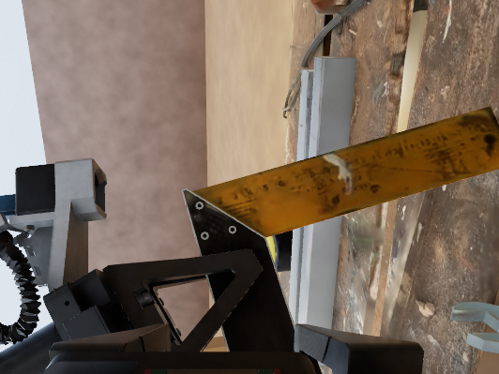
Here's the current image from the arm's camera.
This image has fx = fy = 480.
How far sideways, vertically and forward or back is point <476, 131> from the tool tip? In inches, please. Answer in JSON. Use signs: + is right and down and forward. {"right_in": 5.9, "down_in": -3.3, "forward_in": 4.1}
How far does the open end wrench sit to either side of the jaws? In inches, please. Answer in JSON. Count right as positive. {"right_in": 7.2}
Question for the scene: gripper goes 3 inches ahead in its facing direction — is the open end wrench still beyond it? Answer in JSON. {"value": true}
